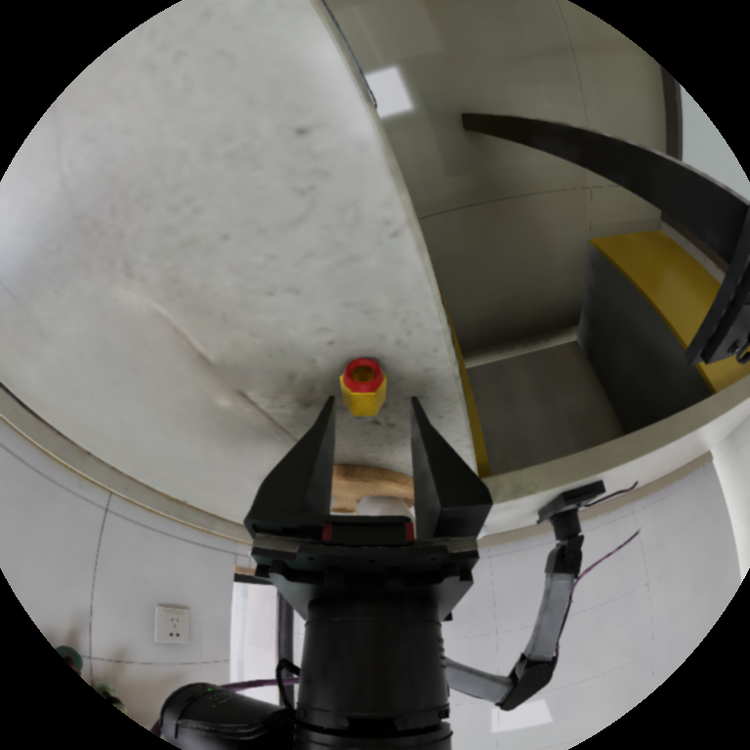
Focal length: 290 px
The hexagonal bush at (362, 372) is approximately 0.024 metres in width.
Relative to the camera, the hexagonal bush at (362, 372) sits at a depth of 0.159 metres.
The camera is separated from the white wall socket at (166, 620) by 0.320 metres.
